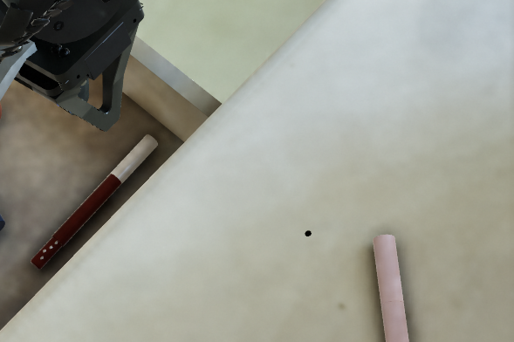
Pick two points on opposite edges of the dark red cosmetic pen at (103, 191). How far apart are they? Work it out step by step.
True size ≈ 13.0 cm
Endpoints: (34, 266), (154, 137)
Size in the image = √((154 - 34)² + (266 - 137)²) = 176 px
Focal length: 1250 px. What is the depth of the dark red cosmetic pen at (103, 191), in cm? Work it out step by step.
Distance = focal length · true size / size in the image = 1250 · 13.0 / 176 = 92.3 cm
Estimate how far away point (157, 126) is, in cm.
94.4
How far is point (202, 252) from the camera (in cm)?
76.7
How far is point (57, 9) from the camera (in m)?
0.536
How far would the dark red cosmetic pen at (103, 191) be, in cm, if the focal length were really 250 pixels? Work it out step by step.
Distance = focal length · true size / size in the image = 250 · 13.0 / 176 = 18.5 cm
